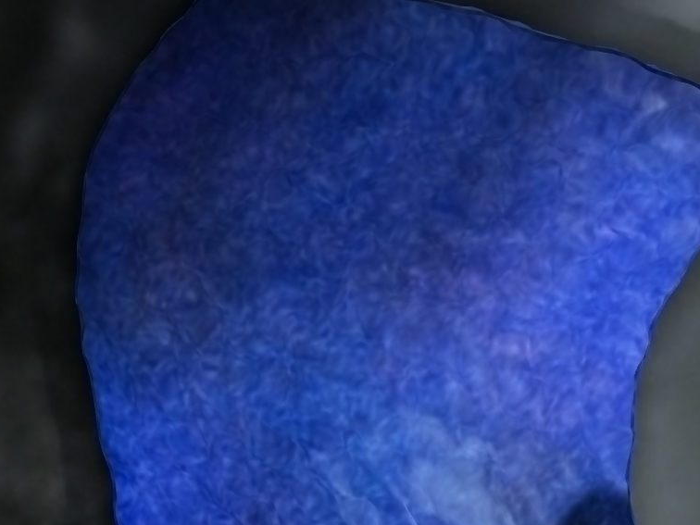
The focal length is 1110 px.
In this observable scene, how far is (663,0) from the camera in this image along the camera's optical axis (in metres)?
0.139

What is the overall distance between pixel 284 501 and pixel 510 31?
0.192ft

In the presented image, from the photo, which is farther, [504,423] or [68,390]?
[68,390]

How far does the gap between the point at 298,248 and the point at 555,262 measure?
2.9 centimetres

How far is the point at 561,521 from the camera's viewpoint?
0.129m

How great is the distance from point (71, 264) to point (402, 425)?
50 mm

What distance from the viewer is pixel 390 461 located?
0.415ft

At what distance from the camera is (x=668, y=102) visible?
4.75 inches

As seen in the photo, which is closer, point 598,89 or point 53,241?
point 598,89

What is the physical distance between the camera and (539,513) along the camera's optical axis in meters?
0.129

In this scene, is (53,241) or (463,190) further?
(53,241)

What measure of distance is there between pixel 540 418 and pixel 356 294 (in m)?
0.026

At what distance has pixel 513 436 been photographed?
5.00 inches

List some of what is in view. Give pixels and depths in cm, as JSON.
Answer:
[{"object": "blue cleaning cloth", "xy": [379, 461], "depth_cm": 12.6}]

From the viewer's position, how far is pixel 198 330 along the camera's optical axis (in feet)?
0.411

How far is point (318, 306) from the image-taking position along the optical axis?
124 millimetres

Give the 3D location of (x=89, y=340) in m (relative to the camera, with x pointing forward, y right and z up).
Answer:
(0.127, -0.030, -0.009)

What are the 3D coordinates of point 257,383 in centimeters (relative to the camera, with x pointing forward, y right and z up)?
(12.5, -1.0, -1.4)
